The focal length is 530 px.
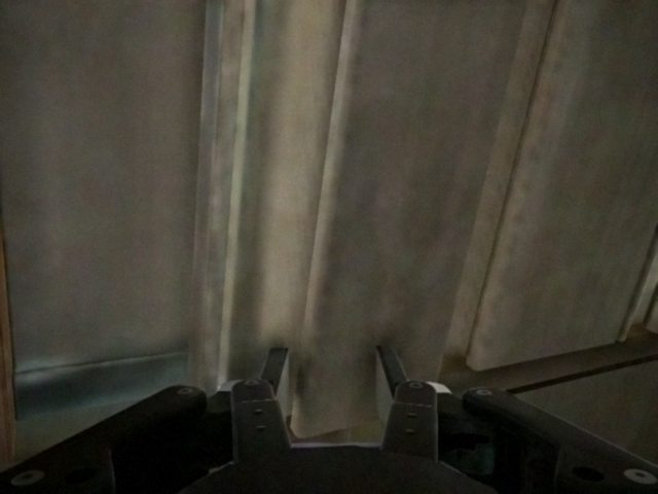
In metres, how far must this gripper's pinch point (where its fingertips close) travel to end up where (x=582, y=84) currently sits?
0.162

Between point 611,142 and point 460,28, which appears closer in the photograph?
point 460,28

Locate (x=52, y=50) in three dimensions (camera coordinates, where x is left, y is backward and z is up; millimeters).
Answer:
(80, -152, 57)

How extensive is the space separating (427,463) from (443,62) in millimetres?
136

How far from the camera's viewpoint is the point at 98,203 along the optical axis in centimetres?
17.3

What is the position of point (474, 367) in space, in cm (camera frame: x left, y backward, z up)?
(-7.3, -26.5, -6.1)

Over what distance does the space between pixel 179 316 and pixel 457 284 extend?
10.9 cm

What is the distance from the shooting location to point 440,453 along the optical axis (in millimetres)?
147

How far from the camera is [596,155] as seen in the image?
0.247 m

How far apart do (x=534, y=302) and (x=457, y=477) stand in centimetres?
21.8

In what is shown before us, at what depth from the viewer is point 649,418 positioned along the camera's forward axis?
0.386 metres

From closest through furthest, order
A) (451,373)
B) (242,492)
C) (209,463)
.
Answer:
(242,492), (209,463), (451,373)

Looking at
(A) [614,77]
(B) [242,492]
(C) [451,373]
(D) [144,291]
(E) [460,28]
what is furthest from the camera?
(C) [451,373]

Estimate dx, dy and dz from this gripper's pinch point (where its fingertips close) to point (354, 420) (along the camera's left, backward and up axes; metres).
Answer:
(-0.009, -0.011, -0.021)

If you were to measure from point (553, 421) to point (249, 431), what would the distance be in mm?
73

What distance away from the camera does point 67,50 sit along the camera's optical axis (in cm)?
15.4

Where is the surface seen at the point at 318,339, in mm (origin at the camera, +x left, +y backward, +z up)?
(4, -186, -32)

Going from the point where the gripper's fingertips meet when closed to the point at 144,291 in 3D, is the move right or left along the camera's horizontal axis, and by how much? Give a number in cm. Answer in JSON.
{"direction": "left", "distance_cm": 6.8}

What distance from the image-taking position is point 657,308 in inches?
13.17

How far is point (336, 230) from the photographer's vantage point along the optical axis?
0.566ft

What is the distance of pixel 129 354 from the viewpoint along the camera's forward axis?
0.197 meters

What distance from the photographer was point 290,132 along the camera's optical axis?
0.551 ft

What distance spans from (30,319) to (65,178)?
50 millimetres

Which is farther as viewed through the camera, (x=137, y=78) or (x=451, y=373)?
(x=451, y=373)

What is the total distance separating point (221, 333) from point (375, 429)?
58.5 cm

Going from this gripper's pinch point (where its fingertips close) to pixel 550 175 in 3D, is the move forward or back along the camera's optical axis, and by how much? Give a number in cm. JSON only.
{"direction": "forward", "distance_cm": 3.9}

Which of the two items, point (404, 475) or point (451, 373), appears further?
point (451, 373)
